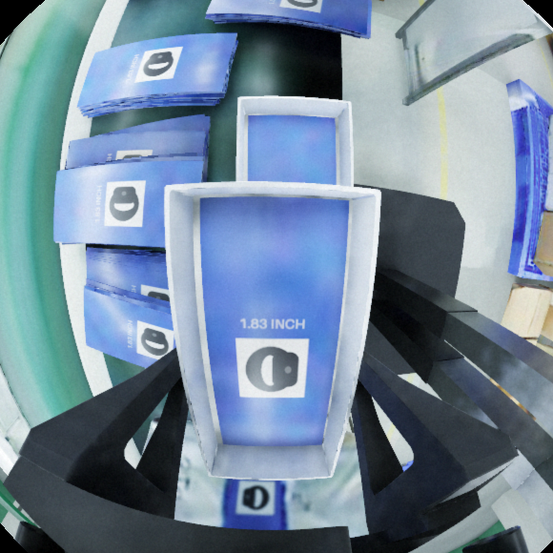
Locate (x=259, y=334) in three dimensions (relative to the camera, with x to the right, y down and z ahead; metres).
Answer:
(-0.007, 0.025, 0.111)

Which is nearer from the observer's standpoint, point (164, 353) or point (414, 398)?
point (414, 398)

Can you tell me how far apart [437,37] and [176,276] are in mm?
1100

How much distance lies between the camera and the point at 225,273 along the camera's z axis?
0.104 meters

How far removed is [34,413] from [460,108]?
5.625ft

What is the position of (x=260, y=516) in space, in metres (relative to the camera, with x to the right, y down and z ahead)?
(-0.016, 0.206, 0.151)

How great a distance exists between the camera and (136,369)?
0.227 m

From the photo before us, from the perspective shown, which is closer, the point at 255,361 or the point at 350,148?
the point at 255,361

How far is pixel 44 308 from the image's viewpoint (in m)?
0.212

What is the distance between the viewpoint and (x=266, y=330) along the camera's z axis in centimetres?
11.0

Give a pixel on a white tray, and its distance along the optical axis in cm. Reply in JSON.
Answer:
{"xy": [182, 263], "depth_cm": 9.0}

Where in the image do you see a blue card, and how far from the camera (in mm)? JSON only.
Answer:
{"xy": [300, 283], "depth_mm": 105}

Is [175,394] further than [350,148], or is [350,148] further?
[350,148]

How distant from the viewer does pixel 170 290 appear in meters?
0.081

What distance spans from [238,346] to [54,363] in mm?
304

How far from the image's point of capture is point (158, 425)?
0.080 metres

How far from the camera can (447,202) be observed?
2.128 ft

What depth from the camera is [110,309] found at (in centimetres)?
18.8

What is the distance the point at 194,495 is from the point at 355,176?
978 millimetres
